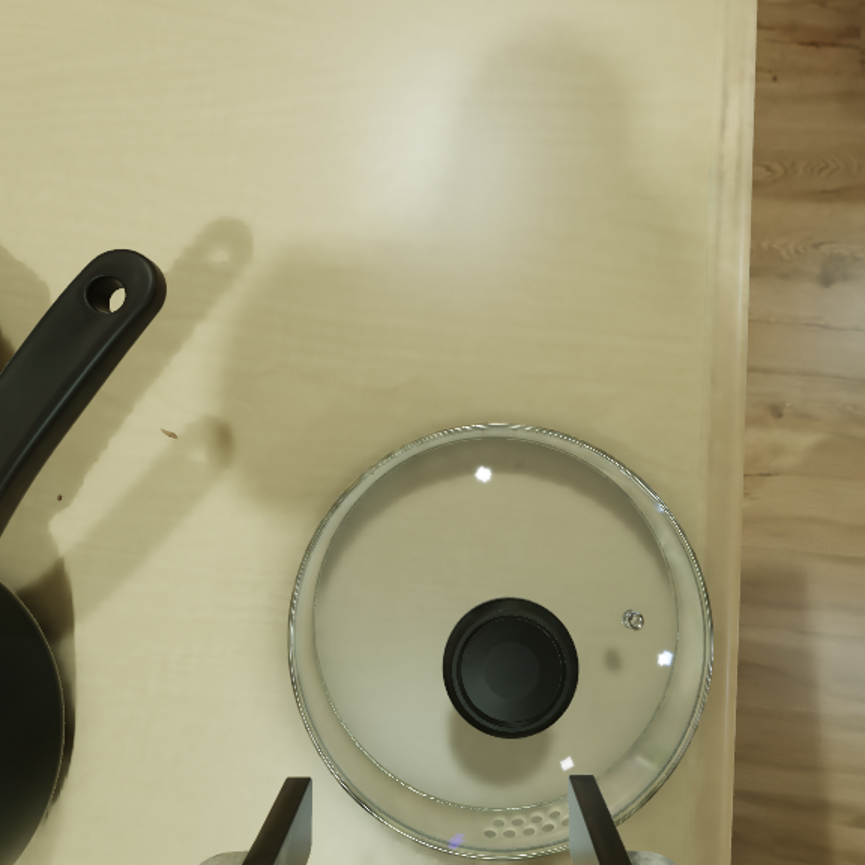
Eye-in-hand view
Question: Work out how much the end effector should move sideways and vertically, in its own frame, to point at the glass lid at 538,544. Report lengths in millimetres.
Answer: right: 43 mm / up: 60 mm

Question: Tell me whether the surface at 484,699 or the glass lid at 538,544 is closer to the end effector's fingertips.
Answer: the surface at 484,699

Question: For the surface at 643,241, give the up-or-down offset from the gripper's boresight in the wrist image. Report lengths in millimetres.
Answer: up: 224 mm

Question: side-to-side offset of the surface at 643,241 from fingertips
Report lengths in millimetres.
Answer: right: 113 mm

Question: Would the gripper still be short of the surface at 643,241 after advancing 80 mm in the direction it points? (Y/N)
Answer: Y

